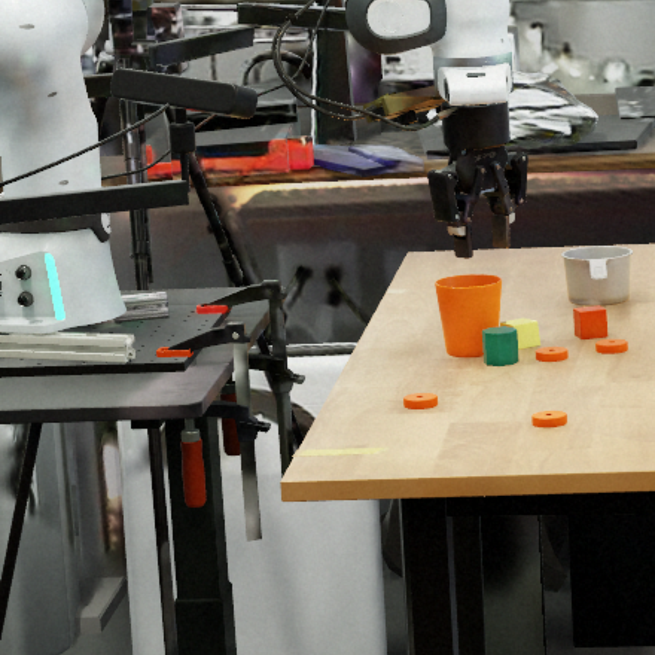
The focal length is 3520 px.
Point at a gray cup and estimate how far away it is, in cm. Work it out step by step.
Position in the image: (611, 270)
Edge pixels: (565, 276), (630, 276)
Size in pixels = 630 − 565 = 65 px
Actual size ≈ 7.9 cm
Distance = focal length × actual size ÷ size in pixels = 3520 × 7.9 ÷ 65 = 427.8 cm
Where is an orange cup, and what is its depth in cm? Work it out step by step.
Position in the image: (462, 296)
Edge pixels: (440, 315), (499, 315)
Size in pixels = 499 − 440 = 59 px
Actual size ≈ 6.7 cm
Distance = focal length × actual size ÷ size in pixels = 3520 × 6.7 ÷ 59 = 399.7 cm
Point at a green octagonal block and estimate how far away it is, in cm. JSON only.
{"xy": [497, 340], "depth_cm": 393.4}
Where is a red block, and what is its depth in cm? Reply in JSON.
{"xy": [588, 322], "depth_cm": 405.4}
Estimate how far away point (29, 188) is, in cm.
390.1
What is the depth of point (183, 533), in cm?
400.5
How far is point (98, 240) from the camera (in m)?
3.936
